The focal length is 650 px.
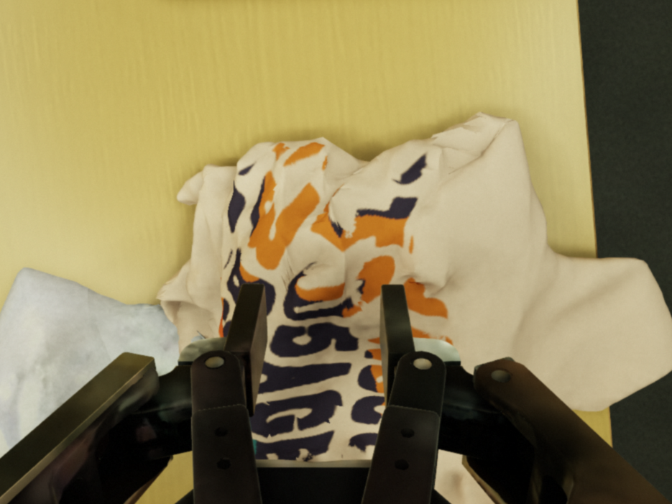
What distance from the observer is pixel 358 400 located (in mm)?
286

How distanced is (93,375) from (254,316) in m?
0.177

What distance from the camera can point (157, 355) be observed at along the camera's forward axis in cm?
31.9

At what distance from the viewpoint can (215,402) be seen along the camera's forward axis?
0.146m

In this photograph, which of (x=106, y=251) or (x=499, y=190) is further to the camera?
(x=106, y=251)

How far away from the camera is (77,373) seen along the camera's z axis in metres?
0.317

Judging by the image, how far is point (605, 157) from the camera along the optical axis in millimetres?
1050

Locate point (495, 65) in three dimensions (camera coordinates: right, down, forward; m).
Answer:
(0.079, -0.092, 0.318)

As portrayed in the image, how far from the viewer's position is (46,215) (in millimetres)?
323

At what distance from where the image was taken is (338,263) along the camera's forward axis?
0.243 metres

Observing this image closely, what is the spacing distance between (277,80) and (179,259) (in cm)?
10.2

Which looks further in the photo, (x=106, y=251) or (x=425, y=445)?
(x=106, y=251)

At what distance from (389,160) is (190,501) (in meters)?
0.172

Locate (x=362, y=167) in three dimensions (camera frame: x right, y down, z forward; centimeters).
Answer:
(1.1, -3.5, 27.0)

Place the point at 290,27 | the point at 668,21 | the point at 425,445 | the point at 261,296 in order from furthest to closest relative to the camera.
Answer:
the point at 668,21, the point at 290,27, the point at 261,296, the point at 425,445

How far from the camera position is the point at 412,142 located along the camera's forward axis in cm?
27.2

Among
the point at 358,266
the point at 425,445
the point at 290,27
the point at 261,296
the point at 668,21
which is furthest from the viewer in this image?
the point at 668,21

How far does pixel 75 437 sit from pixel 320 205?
0.472 ft

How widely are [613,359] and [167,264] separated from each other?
0.746 ft

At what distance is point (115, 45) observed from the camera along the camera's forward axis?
31.7 cm

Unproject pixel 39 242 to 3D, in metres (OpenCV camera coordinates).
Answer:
(-0.148, -0.005, 0.324)

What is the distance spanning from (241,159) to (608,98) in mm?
931

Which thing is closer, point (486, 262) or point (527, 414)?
point (527, 414)
